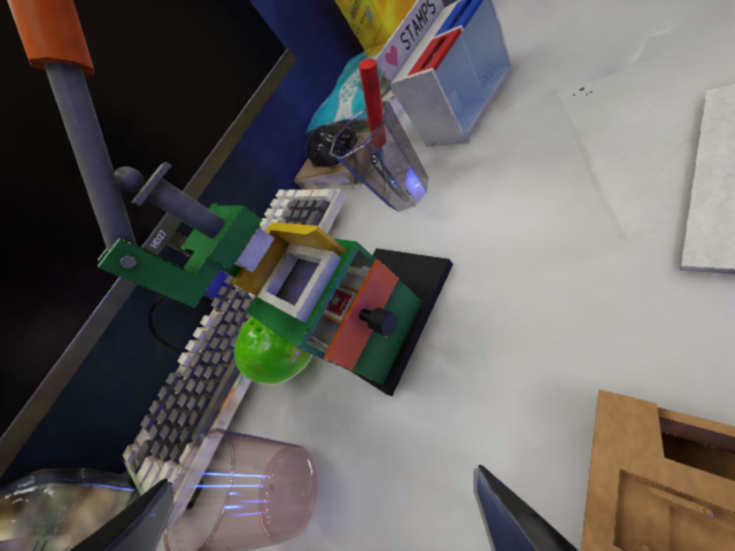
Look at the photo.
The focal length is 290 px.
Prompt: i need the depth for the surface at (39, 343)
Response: about 25.7 centimeters

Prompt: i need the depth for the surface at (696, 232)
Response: about 17.9 centimeters

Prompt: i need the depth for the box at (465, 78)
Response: about 33.0 centimeters

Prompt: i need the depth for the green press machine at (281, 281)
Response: about 23.9 centimeters

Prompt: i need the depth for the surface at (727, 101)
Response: about 20.5 centimeters

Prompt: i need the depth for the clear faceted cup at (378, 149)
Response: about 29.5 centimeters

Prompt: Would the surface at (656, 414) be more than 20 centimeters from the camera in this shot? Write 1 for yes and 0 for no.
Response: 0

